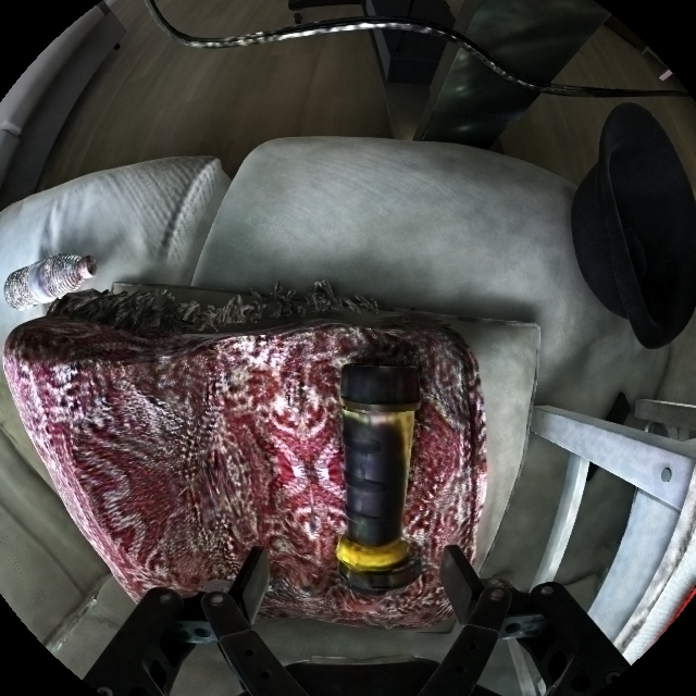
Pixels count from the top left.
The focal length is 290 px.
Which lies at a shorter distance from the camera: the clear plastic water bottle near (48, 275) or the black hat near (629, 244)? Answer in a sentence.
In the comparison between the clear plastic water bottle near (48, 275) and the black hat near (629, 244), the closer to the camera is the black hat.
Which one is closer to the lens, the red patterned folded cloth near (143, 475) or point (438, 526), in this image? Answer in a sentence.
Of the red patterned folded cloth near (143, 475) and point (438, 526), the lower depth value goes to the red patterned folded cloth near (143, 475).
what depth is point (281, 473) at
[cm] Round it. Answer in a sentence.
The scene depth at point (281, 473) is 22 centimetres.
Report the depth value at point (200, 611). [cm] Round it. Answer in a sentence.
The distance between the camera and point (200, 611) comes out to 6 centimetres.
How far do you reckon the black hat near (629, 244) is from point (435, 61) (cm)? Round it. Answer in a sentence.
The black hat near (629, 244) and point (435, 61) sit about 60 centimetres from each other.
